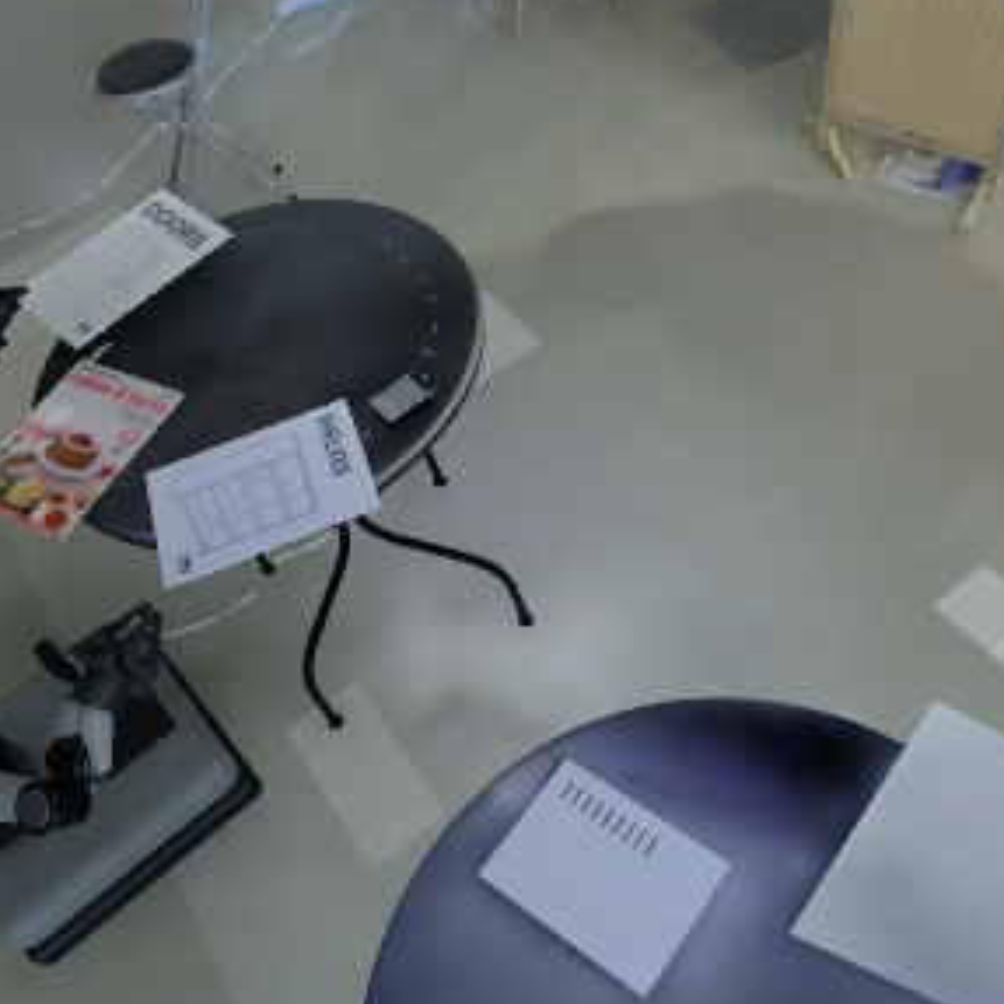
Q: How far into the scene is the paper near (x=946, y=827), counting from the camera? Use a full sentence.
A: Relative to the camera, the paper near (x=946, y=827) sits at a depth of 0.88 m.
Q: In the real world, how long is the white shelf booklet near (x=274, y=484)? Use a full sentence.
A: The longest visible dimension of the white shelf booklet near (x=274, y=484) is 0.30 m.
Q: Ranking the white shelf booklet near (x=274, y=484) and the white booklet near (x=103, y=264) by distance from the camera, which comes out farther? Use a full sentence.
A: Of the two, the white shelf booklet near (x=274, y=484) and the white booklet near (x=103, y=264), the farther is the white booklet.
